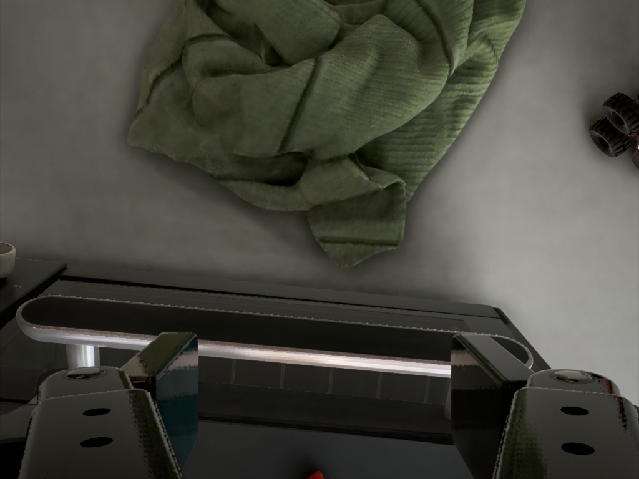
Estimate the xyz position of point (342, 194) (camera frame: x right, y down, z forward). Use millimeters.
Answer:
(14, -27, 414)

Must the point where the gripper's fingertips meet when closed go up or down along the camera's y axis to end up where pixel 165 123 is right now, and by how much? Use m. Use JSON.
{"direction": "up", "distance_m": 0.100}

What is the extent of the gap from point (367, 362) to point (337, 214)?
7.13 inches

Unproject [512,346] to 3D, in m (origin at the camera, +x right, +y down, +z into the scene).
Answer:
(0.078, 0.043, 0.274)

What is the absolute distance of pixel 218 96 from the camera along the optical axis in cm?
39.0

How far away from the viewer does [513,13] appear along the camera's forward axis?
424mm

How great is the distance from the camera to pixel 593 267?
469mm

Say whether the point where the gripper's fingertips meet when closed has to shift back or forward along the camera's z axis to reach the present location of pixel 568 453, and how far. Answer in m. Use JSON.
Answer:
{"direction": "back", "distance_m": 0.086}

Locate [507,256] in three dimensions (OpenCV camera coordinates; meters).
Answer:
(0.130, 0.012, 0.467)

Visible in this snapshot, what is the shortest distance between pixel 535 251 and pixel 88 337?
0.32 meters

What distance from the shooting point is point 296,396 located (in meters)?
0.29

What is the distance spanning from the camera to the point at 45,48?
0.45m

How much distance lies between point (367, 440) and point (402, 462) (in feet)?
0.05

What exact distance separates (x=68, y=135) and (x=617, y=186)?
0.38 meters

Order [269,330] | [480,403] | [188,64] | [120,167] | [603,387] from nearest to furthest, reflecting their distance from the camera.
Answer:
[603,387] → [480,403] → [269,330] → [188,64] → [120,167]

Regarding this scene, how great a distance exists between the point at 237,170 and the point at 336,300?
10.2 centimetres

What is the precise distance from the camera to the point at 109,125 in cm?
45.2

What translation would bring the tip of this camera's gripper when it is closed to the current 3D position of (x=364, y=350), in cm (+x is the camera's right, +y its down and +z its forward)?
(1.7, 1.4, 12.2)

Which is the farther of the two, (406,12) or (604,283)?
(604,283)

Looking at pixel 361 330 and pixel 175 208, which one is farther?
pixel 175 208

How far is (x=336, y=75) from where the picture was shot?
38.0cm

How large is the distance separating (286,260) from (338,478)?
0.21m

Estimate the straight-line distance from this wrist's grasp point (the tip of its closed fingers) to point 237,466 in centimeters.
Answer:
14.7

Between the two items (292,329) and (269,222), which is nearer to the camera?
(292,329)

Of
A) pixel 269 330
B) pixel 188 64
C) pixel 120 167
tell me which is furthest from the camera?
pixel 120 167

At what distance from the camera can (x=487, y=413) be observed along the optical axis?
107 millimetres

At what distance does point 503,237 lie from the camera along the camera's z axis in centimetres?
46.6
